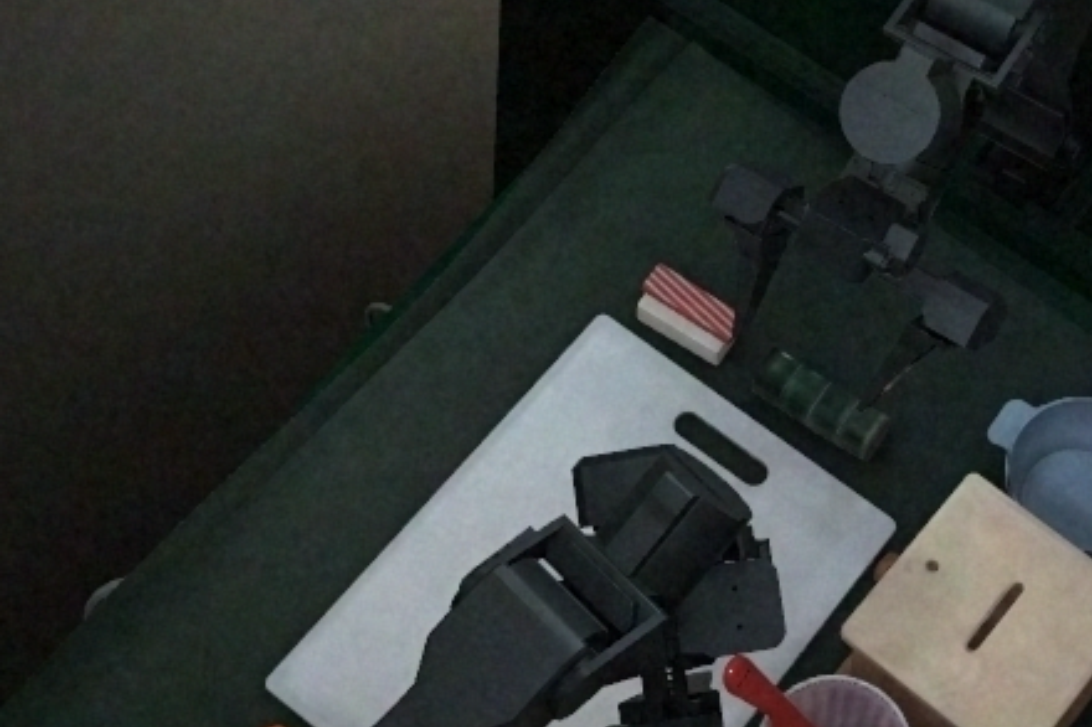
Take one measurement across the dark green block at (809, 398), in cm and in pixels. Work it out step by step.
Physical size ≈ 10.5 cm
Endpoints: (759, 367), (880, 442)
Apparent size = √((880 − 759)² + (442 − 367)²) = 142 px
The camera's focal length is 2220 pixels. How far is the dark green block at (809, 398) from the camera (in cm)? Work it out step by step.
Depth = focal length × physical size / apparent size = 2220 × 10.5 / 142 = 164.2 cm
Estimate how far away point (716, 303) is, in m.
1.660
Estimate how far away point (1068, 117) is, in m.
1.609
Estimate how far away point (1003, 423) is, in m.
1.597
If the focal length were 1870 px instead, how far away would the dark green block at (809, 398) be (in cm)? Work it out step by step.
Depth = focal length × physical size / apparent size = 1870 × 10.5 / 142 = 138.3 cm
